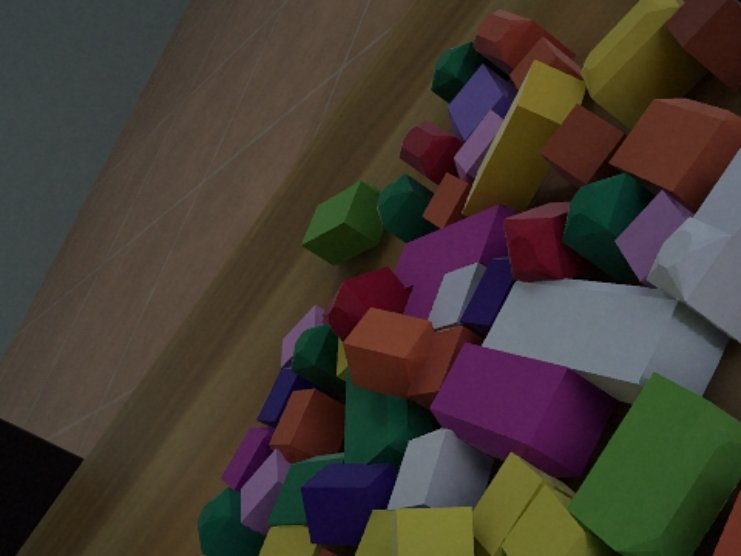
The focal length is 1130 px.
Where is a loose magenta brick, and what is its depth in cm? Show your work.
Location: (561, 422)
Endpoints: (496, 458), (545, 361)
Size in the image = √((545 - 496)² + (458 - 361)²) = 109 px
True size ≈ 1.3 cm
Depth = focal length × true size / size in the image = 1130 × 1.3 / 109 = 13.5 cm
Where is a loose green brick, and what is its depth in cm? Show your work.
Location: (669, 456)
Endpoints: (617, 551), (711, 403)
Size in the image = √((711 - 617)² + (551 - 403)²) = 175 px
True size ≈ 1.6 cm
Depth = focal length × true size / size in the image = 1130 × 1.6 / 175 = 10.3 cm
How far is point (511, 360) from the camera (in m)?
0.13
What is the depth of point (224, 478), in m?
0.19
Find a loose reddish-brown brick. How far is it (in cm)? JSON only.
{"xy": [709, 27], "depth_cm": 13.6}
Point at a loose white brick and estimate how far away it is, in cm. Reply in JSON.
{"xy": [713, 266], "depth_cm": 11.1}
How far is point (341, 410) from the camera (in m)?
0.18
